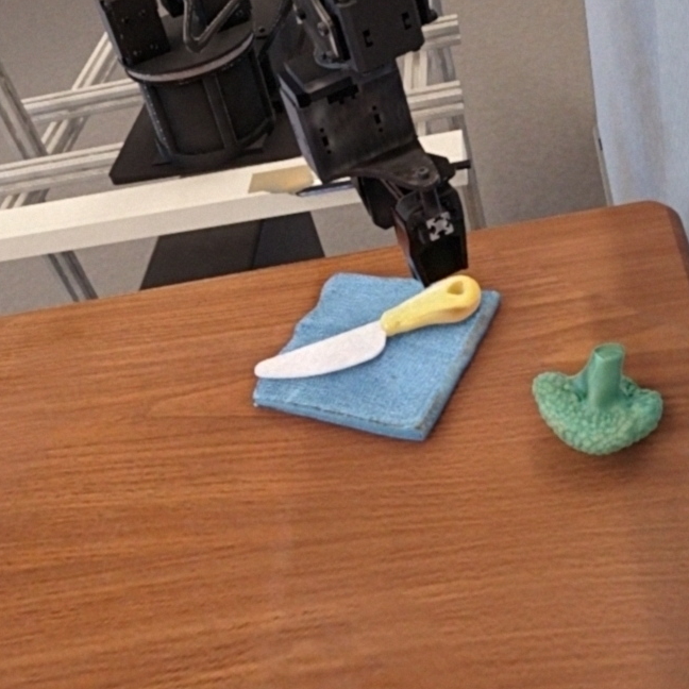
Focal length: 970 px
### Give me the depth of the blue cloth at [385, 391].
[1] 48.6 cm [2] 71.6 cm
1

### Verify: the toy knife at [416, 311] has smaller depth from the camera than the green broccoli at [602, 416].
[1] No [2] Yes
1

### Any idea how far the toy knife at [416, 311] is from the blue cloth at [385, 391]?
[1] 5.1 cm [2] 10.9 cm
1

### What distance separates pixel [111, 633] from the camera?
[1] 160.4 cm [2] 43.3 cm [3] 83.3 cm [4] 308.6 cm
2

### Say the depth of pixel [401, 469].
[1] 443.5 cm [2] 97.6 cm [3] 45.8 cm [4] 208.0 cm
3

### please estimate depth for pixel [433, 419]
[1] 46.8 cm [2] 22.8 cm
1

### camera distance: pixel [470, 15] less than pixel [198, 124]?
[1] Yes [2] No
2

### Pixel [433, 419] to pixel [147, 183], how far?
[1] 93.7 cm [2] 164.1 cm
2

